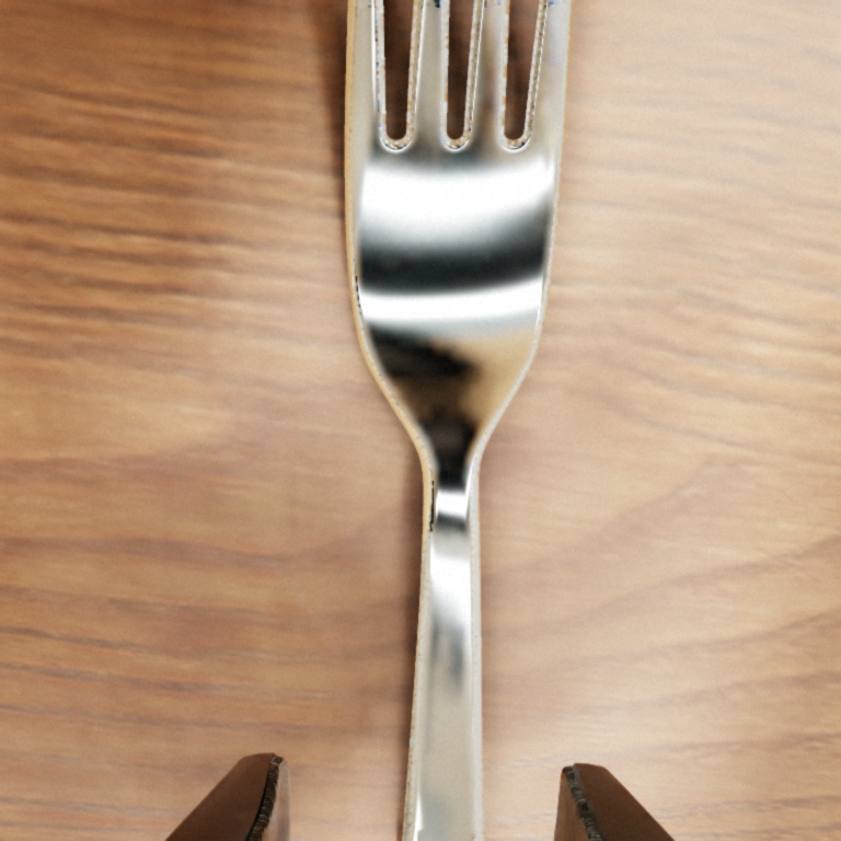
Query: Work out how much the end effector should move sideways and vertically to point at the silver metal fork at (435,288). [mm]
Result: 1 right, 44 up
Query: Work out how much the end effector should move sideways and vertically to point at the surface at (431,427). [mm]
Result: 1 right, 27 up
Query: Work out how much the end effector should move sideways and vertically to point at the surface at (281,566). [mm]
Result: 20 left, 4 up
Query: Does the surface at (774,709) appear on the left or right relative to the tool tip?
Result: right
Query: If I'm looking through this camera, how far away is the silver metal fork at (435,288) (mm)?
Result: 117
Query: How far must you still advance to be level with the surface at (281,566) (mm)?
Result: 41
Query: Tell me the distance from the viewpoint to the surface at (431,427). [mm]
Result: 120
